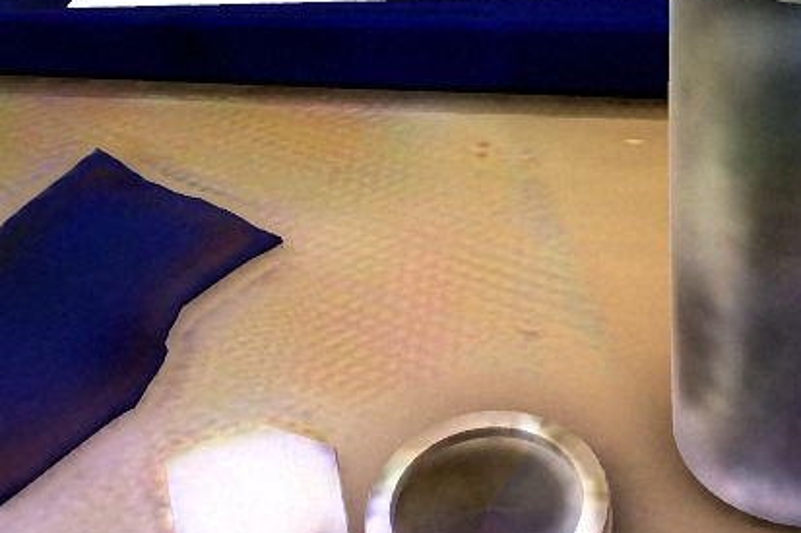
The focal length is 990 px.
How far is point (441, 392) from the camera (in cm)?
25.2
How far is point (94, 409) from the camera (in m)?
0.258
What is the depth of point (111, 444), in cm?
25.0
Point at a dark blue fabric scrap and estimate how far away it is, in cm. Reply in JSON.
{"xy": [88, 324], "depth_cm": 28.6}
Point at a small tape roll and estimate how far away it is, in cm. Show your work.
Pixel: (538, 524)
Edge pixels: (364, 520), (610, 520)
Apparent size = 610 - 364 = 246 px
Real size ≈ 5.2 cm
Depth = focal length * real size / apparent size = 990 * 5.2 / 246 = 20.9 cm
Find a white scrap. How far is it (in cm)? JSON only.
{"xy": [278, 491], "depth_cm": 23.0}
